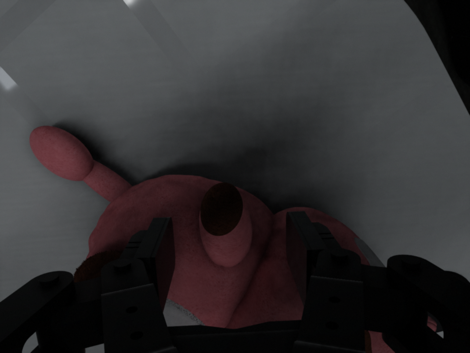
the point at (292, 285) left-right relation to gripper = right
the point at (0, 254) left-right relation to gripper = left
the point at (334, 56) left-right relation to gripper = right
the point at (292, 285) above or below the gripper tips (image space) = below
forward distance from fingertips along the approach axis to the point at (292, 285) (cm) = 1.6
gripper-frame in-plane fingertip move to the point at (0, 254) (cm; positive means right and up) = [-15.5, -5.7]
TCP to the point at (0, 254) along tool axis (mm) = 106
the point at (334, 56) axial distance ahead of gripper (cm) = 9.4
